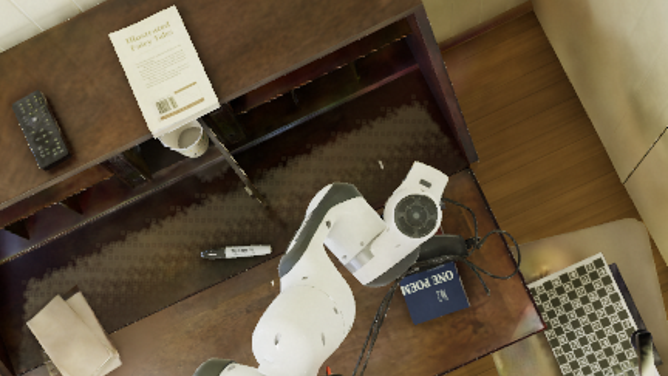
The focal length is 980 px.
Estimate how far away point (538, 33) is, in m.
2.71
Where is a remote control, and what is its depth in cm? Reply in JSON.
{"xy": [44, 119], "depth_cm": 171.4}
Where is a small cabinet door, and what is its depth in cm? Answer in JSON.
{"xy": [231, 161], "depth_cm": 170.0}
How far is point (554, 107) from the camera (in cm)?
267.0
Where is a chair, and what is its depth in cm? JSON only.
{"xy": [537, 370], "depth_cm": 210.8}
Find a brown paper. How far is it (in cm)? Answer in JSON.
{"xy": [90, 344], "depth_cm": 191.7}
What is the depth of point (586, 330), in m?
2.07
